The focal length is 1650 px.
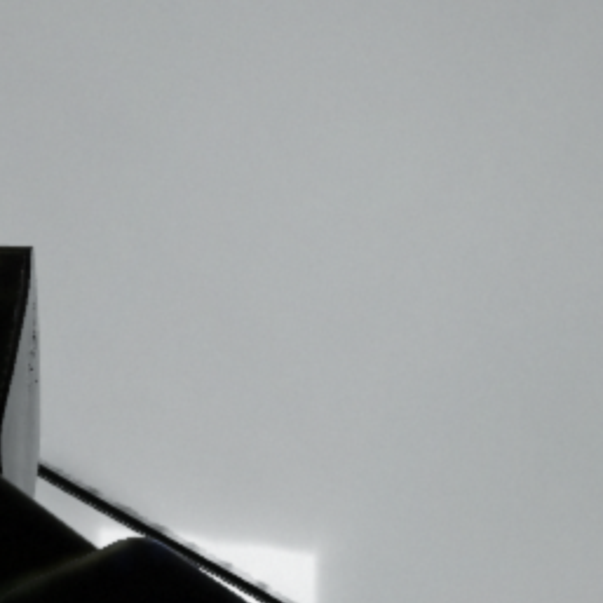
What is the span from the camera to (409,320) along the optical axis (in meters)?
0.487

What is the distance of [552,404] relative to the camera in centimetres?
49.1

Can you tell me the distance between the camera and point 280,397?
1.643ft

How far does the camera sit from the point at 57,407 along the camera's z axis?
511 millimetres

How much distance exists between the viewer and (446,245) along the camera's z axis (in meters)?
0.478

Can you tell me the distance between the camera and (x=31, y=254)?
0.151 metres

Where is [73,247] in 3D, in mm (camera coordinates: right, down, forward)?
(-68, -16, 491)

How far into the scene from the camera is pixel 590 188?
0.467m

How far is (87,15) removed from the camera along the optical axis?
466mm

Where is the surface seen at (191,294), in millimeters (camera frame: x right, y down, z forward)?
(-33, -2, 492)

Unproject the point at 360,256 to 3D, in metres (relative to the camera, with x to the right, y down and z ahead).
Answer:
(0.017, -0.013, 0.482)

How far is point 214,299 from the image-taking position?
49.2cm
